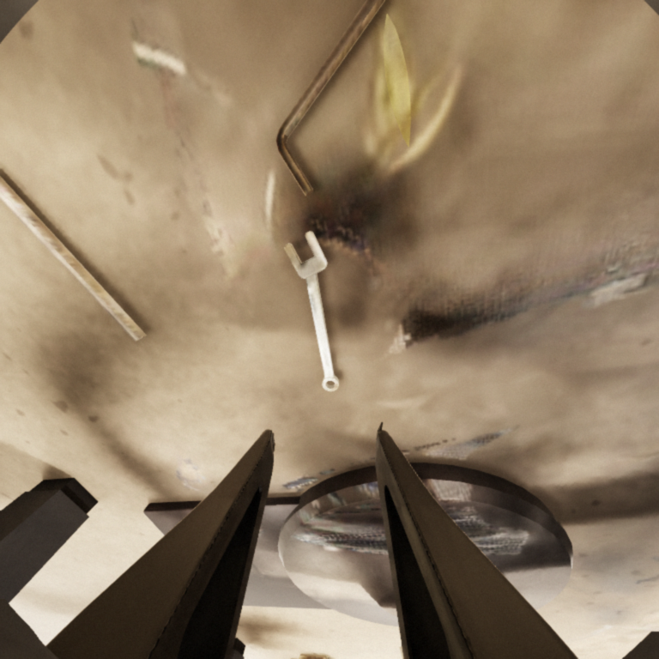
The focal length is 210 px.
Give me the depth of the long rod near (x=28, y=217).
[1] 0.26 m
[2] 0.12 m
[2]
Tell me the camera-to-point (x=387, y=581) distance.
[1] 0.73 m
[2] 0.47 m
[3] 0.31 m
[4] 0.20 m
[4]
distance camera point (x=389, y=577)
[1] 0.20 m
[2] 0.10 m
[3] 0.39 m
[1]
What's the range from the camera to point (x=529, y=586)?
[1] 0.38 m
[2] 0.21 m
[2]
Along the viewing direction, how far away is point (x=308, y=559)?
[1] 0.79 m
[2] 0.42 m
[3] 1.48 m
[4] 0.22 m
[4]
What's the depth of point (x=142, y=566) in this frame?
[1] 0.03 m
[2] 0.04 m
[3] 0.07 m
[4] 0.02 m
[2]
